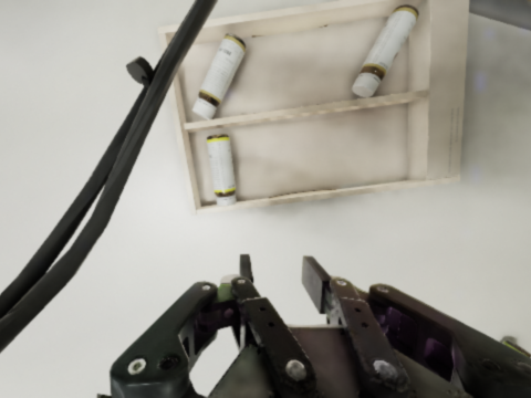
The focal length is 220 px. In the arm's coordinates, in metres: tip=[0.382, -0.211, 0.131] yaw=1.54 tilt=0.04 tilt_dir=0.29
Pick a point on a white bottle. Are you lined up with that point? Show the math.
White bottle: pixel (406, 21)
Going straight down, the gripper lands at: (258, 224)
Error right in the image ≈ 0.126 m
Error up in the image ≈ 0.204 m
Image right, in the arm's axes = (cos(yaw), sin(yaw)) = (cos(1.54), sin(1.54)) = (0.031, 1.000)
Image up, in the arm's axes = (-sin(yaw), cos(yaw)) = (-1.000, 0.031)
Move = error right × image right + error up × image up = 0.126 × (0.031, 1.000) + 0.204 × (-1.000, 0.031) = (-0.200, 0.132) m
Target = tip + move = (0.382, -0.211) + (-0.200, 0.132) = (0.182, -0.079) m
Distance to move = √((-0.200)² + 0.132²) = 0.240 m
Lined up (within 0.02 m)? 0.240 ≥ 0.02, so no
